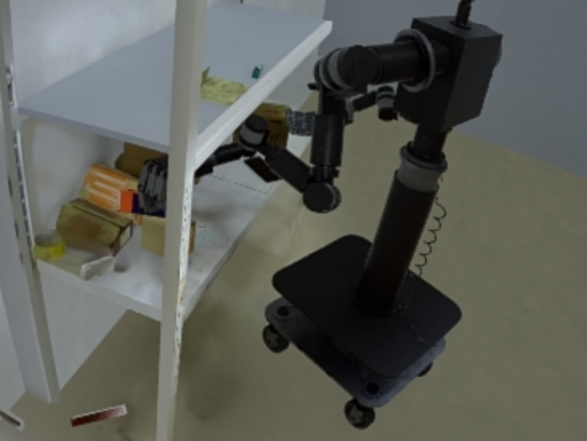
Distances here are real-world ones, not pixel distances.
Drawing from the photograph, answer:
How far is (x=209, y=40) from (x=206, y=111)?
592 millimetres

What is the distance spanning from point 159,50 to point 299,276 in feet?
3.266

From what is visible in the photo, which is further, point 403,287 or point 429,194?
point 403,287

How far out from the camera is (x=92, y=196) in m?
1.560

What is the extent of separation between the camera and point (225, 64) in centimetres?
155.2

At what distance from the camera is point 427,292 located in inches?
84.61

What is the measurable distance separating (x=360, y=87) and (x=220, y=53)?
0.606m

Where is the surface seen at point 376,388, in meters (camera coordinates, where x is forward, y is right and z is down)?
(1.897, 0.318, 0.605)

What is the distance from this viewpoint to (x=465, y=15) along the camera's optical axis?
56.08 inches

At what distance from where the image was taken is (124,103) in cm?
123.2

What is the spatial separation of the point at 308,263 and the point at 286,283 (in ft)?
0.530

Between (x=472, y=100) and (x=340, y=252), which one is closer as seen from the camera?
(x=472, y=100)

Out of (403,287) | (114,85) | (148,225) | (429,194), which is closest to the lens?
(114,85)

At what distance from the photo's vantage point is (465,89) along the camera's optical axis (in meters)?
1.477

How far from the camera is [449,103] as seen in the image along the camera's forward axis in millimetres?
1437

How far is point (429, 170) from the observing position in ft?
5.391

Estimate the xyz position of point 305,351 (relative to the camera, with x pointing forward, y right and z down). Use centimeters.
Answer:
(200.2, 5.4, 49.4)
